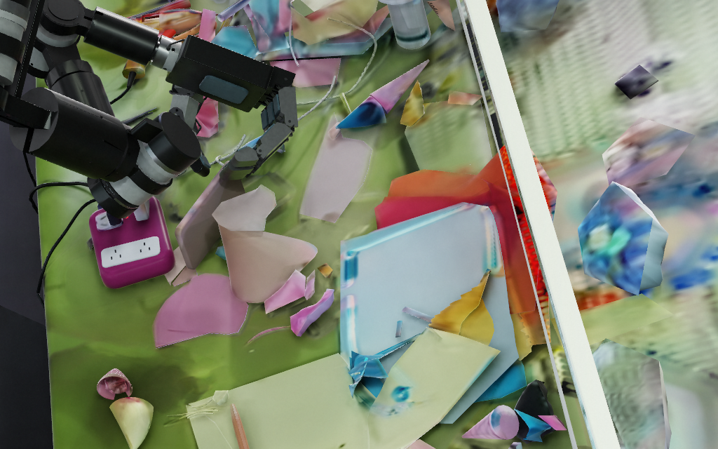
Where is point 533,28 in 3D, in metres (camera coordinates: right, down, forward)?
(0.246, -0.275, 4.049)

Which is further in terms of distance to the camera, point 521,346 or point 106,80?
point 106,80

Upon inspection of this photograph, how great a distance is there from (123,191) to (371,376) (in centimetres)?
39.2

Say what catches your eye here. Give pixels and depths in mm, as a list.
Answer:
- magenta power strip [153,249]: 3830 mm
- pink paper sheet [199,313]: 3767 mm
- light yellow paper sheet [451,358]: 3576 mm
- beige curved paper [245,242]: 3742 mm

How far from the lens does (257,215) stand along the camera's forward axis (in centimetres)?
371.4

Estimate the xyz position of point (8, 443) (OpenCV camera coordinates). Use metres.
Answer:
(-0.516, 0.321, 4.240)

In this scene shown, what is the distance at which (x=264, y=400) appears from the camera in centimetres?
361.6

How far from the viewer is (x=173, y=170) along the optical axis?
3.611m

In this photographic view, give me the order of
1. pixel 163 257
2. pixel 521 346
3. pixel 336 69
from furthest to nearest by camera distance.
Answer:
pixel 336 69 → pixel 163 257 → pixel 521 346

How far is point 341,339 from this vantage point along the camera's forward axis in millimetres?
3666

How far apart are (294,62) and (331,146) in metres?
0.202

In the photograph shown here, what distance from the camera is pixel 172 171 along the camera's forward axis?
3613mm

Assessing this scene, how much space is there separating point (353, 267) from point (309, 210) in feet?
0.492

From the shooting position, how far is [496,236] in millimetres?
3694

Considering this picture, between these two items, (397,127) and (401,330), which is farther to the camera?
(397,127)

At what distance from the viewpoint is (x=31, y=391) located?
431.2cm

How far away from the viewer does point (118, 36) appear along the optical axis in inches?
148.37

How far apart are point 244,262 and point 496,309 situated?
0.354 meters
